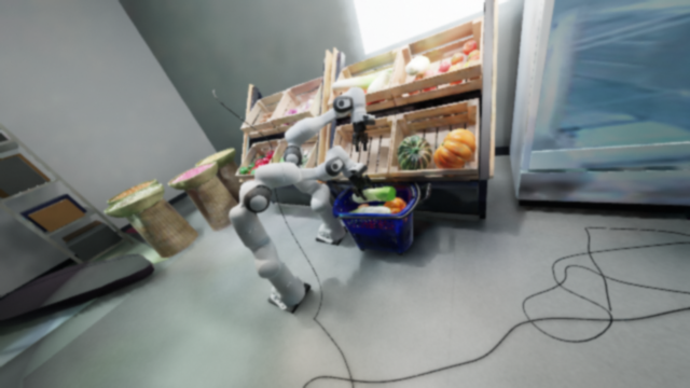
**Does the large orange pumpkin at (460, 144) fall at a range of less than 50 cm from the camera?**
No

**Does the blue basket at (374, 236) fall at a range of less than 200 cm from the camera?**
Yes

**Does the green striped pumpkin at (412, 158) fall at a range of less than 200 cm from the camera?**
Yes

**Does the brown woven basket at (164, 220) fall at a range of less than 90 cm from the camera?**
No

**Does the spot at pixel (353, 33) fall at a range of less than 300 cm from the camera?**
Yes

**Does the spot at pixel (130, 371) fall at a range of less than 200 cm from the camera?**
Yes

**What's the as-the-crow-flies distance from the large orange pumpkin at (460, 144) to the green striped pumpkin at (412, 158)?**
About 23.4 cm

